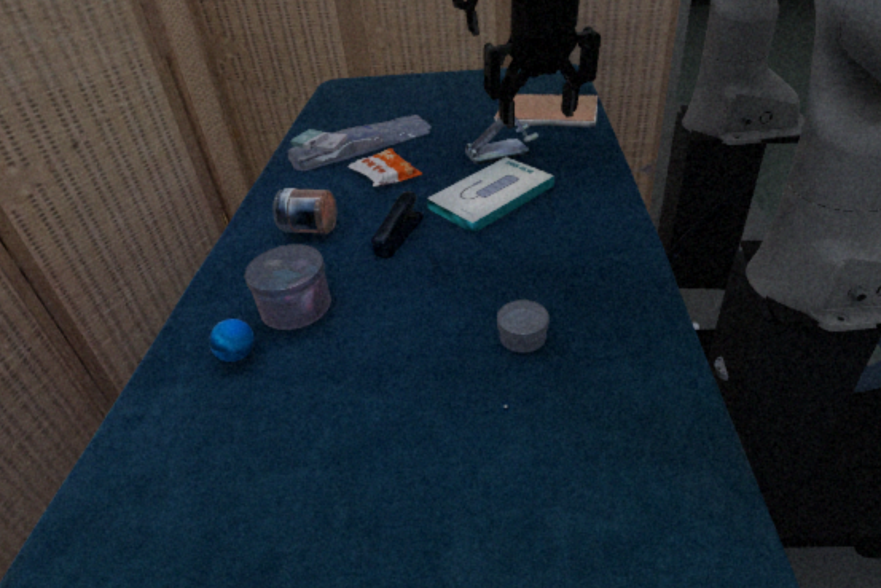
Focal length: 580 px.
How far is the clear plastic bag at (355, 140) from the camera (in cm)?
126.4
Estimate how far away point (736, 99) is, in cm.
105.0
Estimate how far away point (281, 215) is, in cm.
90.4
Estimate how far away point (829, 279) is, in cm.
66.7
